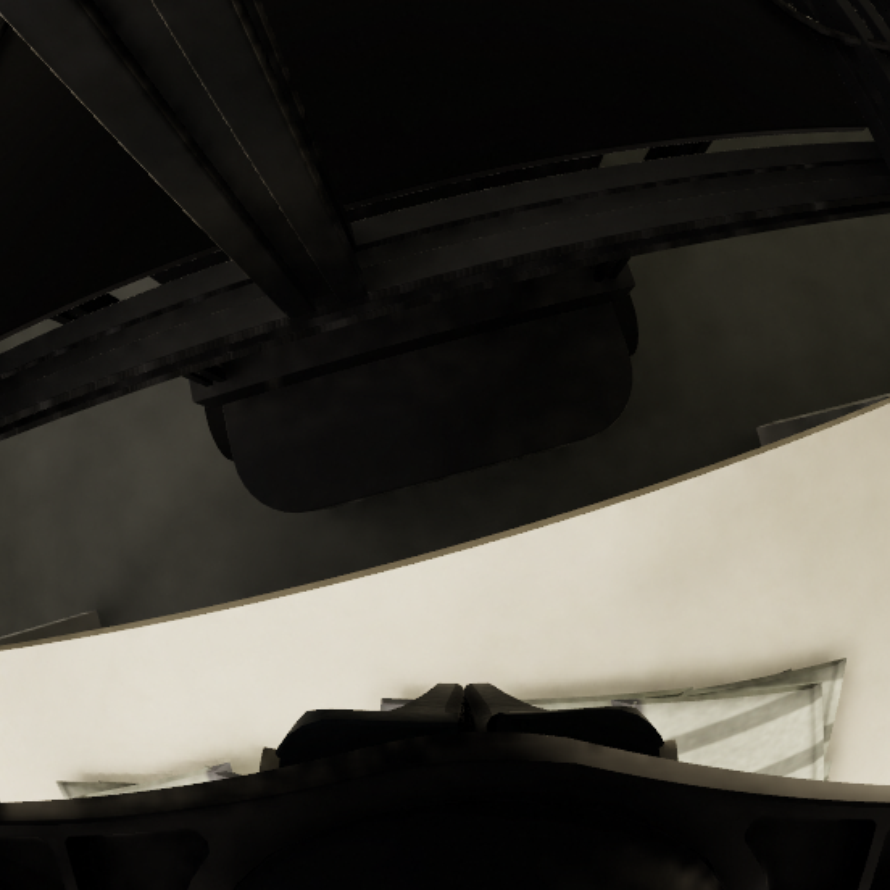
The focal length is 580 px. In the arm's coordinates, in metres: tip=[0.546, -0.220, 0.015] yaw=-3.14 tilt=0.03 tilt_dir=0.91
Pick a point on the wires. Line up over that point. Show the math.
Wires: at (852, 39)
Going straight down, the gripper lands at: (462, 668)
Gap right in the image ~ 0.191 m
Gap up in the image ~ 0.267 m
Image right, in the arm's axes = (cos(yaw), sin(yaw)) = (cos(-3.14), sin(-3.14)) = (-1.000, -0.002)
Image up, in the arm's axes = (-sin(yaw), cos(yaw)) = (0.002, -1.000)
Move = gap right * image right + gap up * image up = 0.191 * (-1.000, -0.002) + 0.267 * (0.002, -1.000) = (-0.190, -0.267) m
Goal = tip + move = (0.546, -0.220) + (-0.190, -0.267) = (0.356, -0.487) m
Length of the move = sqrt((-0.190)**2 + (-0.267)**2) = 0.328 m
Lined up already (within 0.02 m)? 0.328 >= 0.02, so no
